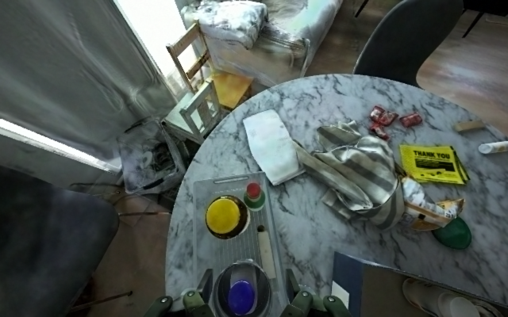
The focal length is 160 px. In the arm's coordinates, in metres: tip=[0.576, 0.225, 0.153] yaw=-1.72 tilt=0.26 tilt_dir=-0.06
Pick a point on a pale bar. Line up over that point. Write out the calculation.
Pale bar: pixel (264, 250)
Spot straight below the gripper: (254, 246)
Error right in the picture ≈ 0.025 m
Error up in the picture ≈ -0.006 m
Picture right, in the arm's axes = (cos(yaw), sin(yaw)) = (cos(-1.72), sin(-1.72)) = (-0.149, -0.989)
Picture up, in the arm's axes = (-sin(yaw), cos(yaw)) = (0.989, -0.149)
Move = error right * picture right + error up * picture up = 0.025 * (-0.149, -0.989) + (-0.006) * (0.989, -0.149) = (-0.010, -0.024) m
Target = tip + move = (0.576, 0.225) + (-0.010, -0.024) = (0.566, 0.201) m
Distance to move = sqrt((-0.010)^2 + (-0.024)^2) = 0.026 m
Lined up before moving (within 0.02 m)? 0.026 >= 0.02, so no
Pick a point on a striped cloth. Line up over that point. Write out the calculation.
Striped cloth: pixel (361, 164)
Spot straight below the gripper: (254, 246)
Error right in the picture ≈ 0.271 m
Error up in the picture ≈ 0.191 m
Picture right, in the arm's axes = (cos(yaw), sin(yaw)) = (cos(-1.72), sin(-1.72)) = (-0.149, -0.989)
Picture up, in the arm's axes = (-sin(yaw), cos(yaw)) = (0.989, -0.149)
Move = error right * picture right + error up * picture up = 0.271 * (-0.149, -0.989) + 0.191 * (0.989, -0.149) = (0.149, -0.296) m
Target = tip + move = (0.576, 0.225) + (0.149, -0.296) = (0.725, -0.071) m
Distance to move = sqrt(0.149^2 + (-0.296)^2) = 0.331 m
Lined up before moving (within 0.02 m)? 0.331 >= 0.02, so no
